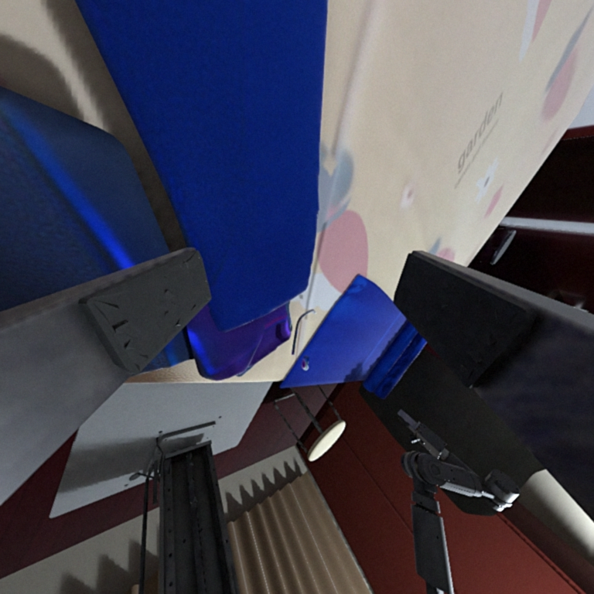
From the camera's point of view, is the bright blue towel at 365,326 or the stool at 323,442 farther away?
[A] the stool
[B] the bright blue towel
[A] the stool
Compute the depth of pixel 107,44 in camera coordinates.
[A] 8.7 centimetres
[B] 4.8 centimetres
[A] 8.7 centimetres
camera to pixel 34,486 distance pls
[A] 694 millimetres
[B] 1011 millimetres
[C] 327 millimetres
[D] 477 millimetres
[A] 694 millimetres
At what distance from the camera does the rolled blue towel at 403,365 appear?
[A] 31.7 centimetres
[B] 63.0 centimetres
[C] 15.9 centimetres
[B] 63.0 centimetres
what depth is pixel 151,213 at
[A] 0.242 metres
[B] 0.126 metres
[B] 0.126 metres
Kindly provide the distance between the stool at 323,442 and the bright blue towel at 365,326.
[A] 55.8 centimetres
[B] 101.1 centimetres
[B] 101.1 centimetres
